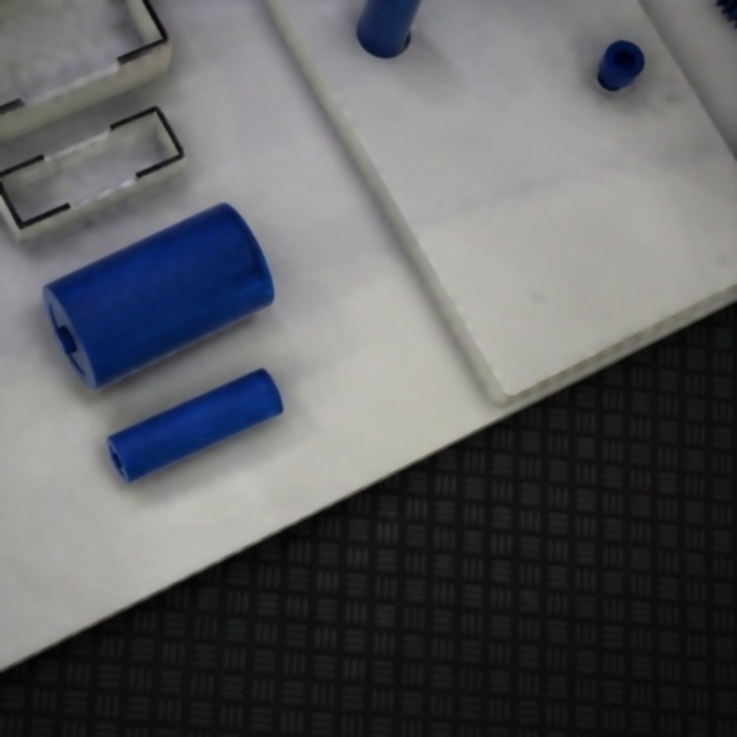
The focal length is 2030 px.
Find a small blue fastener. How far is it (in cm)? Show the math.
Pixel: (614, 75)
Opposite edges: (605, 89), (634, 43)
Size in pixels = √((634 - 605)² + (89 - 43)²) = 54 px
Actual size ≈ 1.8 cm
Distance from the camera = focal length · actual size / size in pixels = 2030 · 1.8 / 54 = 67.7 cm
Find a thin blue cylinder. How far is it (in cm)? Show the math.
Pixel: (161, 433)
Opposite edges: (112, 462), (277, 387)
Size in pixels = √((277 - 112)² + (462 - 387)²) = 181 px
Actual size ≈ 5.2 cm
Distance from the camera = focal length · actual size / size in pixels = 2030 · 5.2 / 181 = 58.3 cm
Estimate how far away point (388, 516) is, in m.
0.60
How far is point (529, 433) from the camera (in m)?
0.61
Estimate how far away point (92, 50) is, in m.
0.62
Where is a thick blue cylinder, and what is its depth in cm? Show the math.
Pixel: (124, 303)
Opposite edges: (57, 344), (260, 246)
Size in pixels = √((260 - 57)² + (344 - 246)²) = 225 px
Actual size ≈ 6.3 cm
Distance from the camera = focal length · actual size / size in pixels = 2030 · 6.3 / 225 = 56.8 cm
